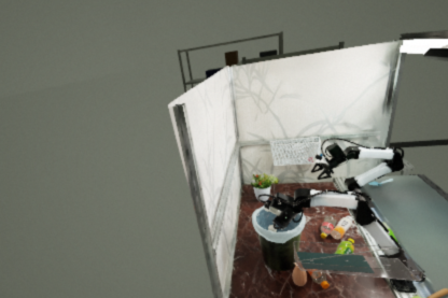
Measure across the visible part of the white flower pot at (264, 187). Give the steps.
True size ~ 17.3 cm
Edge pixels: (253, 174), (270, 192)
Size in pixels = sqrt((270 - 253)**2 + (192 - 174)**2) = 25 px
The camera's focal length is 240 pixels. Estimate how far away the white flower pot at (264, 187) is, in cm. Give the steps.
Distance from the camera = focal length * true size / size in pixels = 240 * 17.3 / 25 = 166.1 cm
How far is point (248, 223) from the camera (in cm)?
160.4
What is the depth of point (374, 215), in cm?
100.7
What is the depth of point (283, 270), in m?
1.23
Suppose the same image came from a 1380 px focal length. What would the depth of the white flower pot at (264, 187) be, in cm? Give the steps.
Distance from the camera = focal length * true size / size in pixels = 1380 * 17.3 / 25 = 955.0 cm
